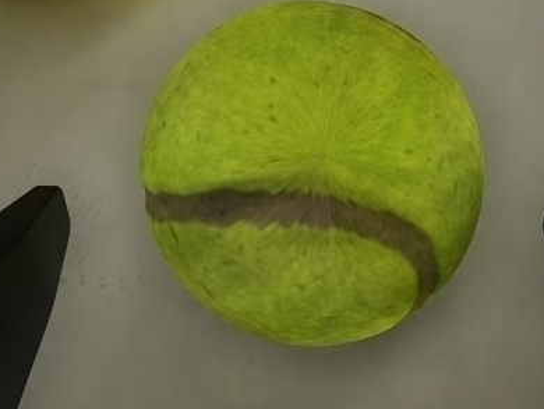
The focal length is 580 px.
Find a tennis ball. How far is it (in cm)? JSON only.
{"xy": [350, 186], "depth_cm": 8.0}
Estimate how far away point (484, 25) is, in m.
0.147
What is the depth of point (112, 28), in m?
0.147
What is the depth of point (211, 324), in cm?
14.0
